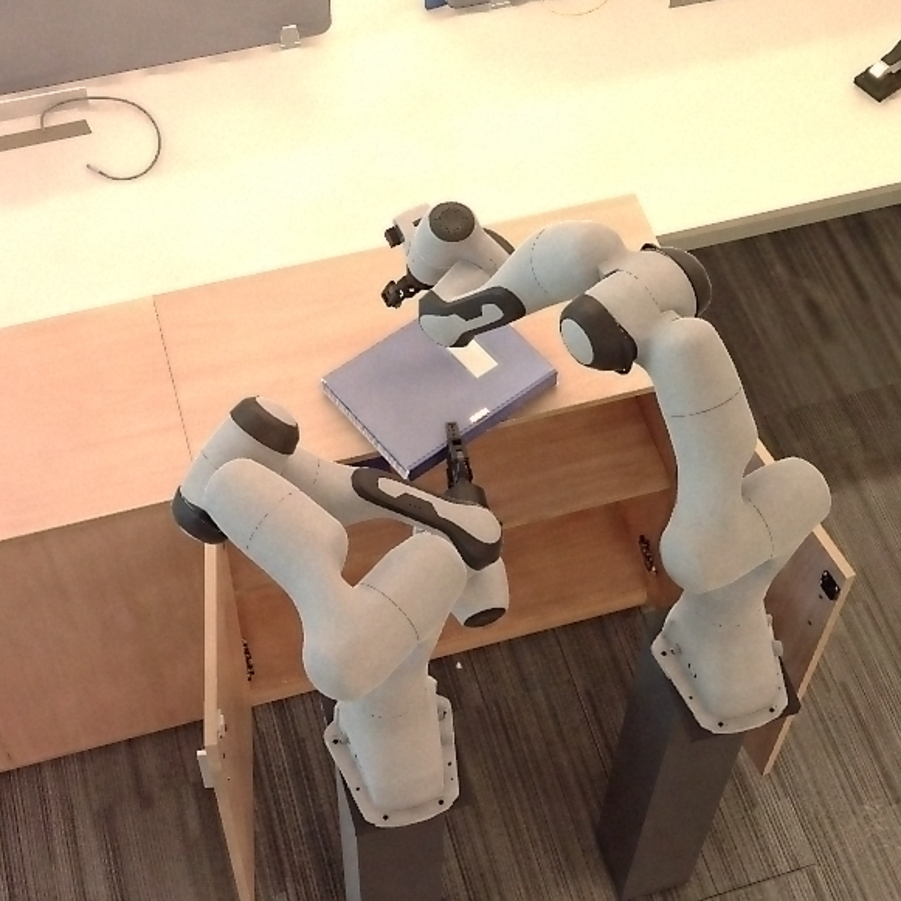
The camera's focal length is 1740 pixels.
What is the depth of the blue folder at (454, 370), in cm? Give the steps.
True size ~ 32.3 cm
Endpoints: (362, 432), (515, 330)
Size in the image = sqrt((515 - 362)**2 + (432 - 330)**2) = 184 px
Distance from the camera = focal length * true size / size in the image = 1740 * 32.3 / 184 = 305.4 cm
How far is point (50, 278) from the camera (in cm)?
325.3
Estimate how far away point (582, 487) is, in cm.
331.0
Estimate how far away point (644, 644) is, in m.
2.724
